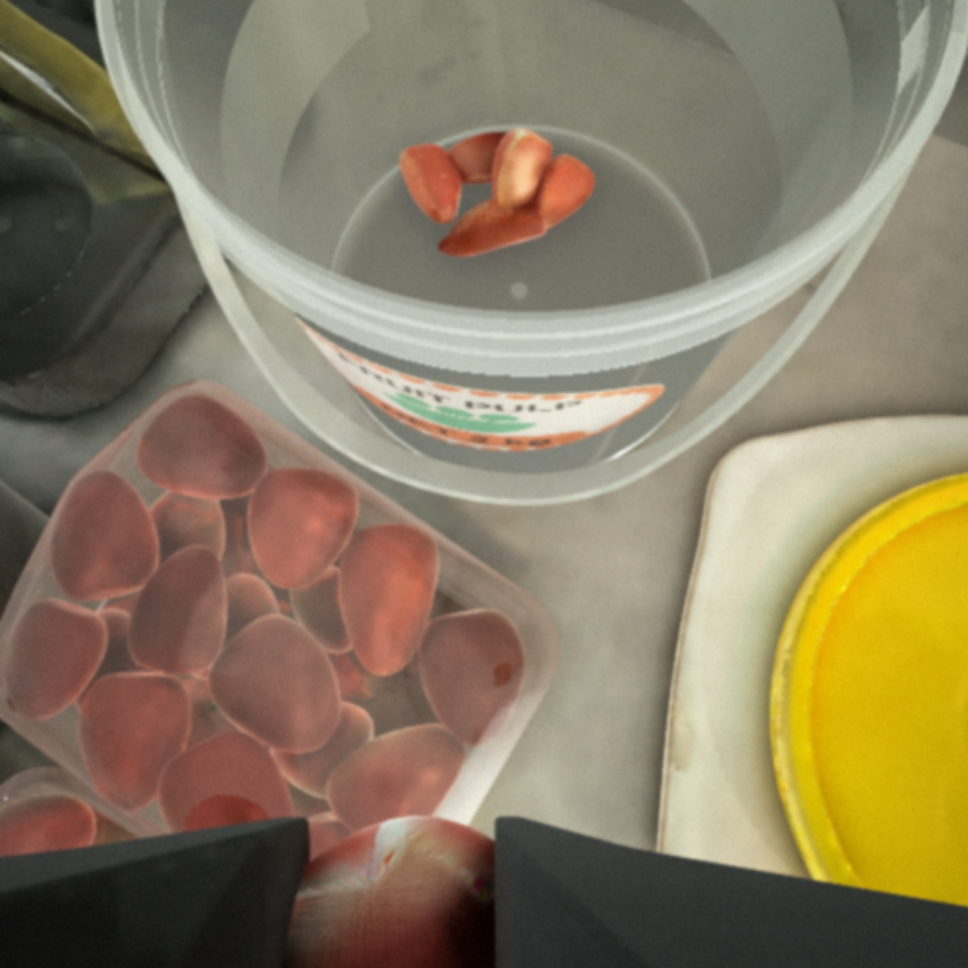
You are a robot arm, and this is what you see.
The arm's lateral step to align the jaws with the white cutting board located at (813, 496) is 11.6 centimeters to the right.
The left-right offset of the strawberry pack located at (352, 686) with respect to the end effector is 2.8 centimeters to the left.
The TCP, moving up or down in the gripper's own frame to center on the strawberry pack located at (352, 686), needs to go 3.2 centimeters down.
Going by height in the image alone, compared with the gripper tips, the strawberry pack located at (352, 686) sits higher.
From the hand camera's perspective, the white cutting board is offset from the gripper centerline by 1.4 centimeters up.
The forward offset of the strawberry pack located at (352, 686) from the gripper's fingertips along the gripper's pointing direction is 16.2 centimeters.
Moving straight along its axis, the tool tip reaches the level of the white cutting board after 21.6 centimeters.
